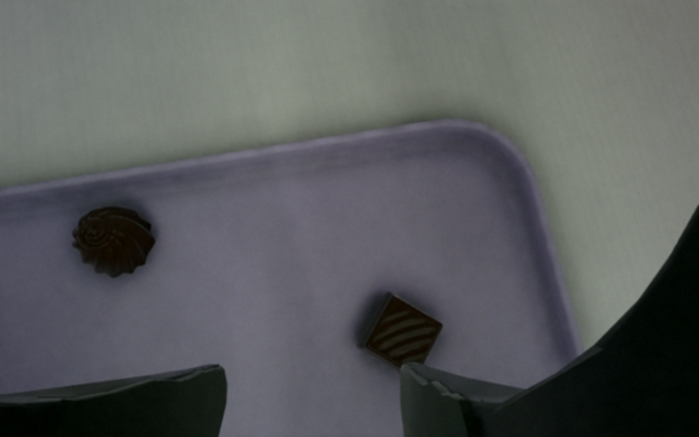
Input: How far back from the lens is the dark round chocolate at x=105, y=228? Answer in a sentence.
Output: The camera is 18.6 centimeters from the dark round chocolate at x=105, y=228.
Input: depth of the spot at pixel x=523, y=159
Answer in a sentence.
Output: That's 20.6 centimeters.
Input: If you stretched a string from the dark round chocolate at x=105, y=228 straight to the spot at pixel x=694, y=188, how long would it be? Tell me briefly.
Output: approx 25.6 centimeters
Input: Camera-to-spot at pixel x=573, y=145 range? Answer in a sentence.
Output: That's 22.5 centimeters.
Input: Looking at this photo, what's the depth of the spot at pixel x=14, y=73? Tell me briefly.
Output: Approximately 22.6 centimeters.
